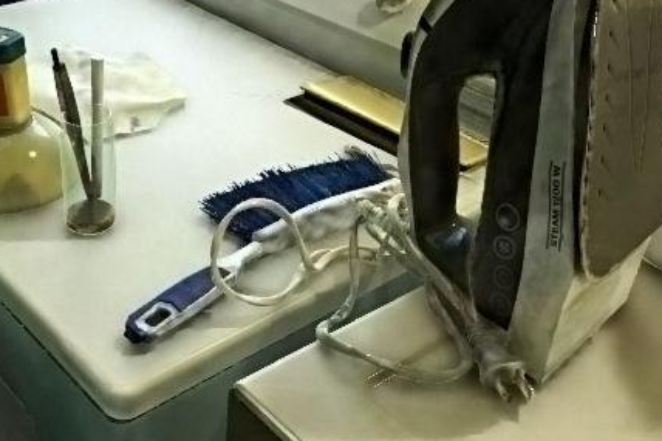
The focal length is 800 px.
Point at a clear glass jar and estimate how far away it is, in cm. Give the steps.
Location: (88, 205)
Edges: (60, 142), (114, 138)
Size in the image = sqrt((114 - 60)^2 + (142 - 138)^2) = 54 px
Physical size ≈ 4.2 cm
Depth = focal length * physical size / size in the image = 800 * 4.2 / 54 = 62.2 cm
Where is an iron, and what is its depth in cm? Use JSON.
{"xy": [593, 124], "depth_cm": 36.0}
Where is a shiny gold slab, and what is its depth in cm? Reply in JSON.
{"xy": [341, 93], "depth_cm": 87.6}
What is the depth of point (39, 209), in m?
0.706
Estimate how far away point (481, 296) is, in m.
0.451
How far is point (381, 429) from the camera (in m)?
0.414
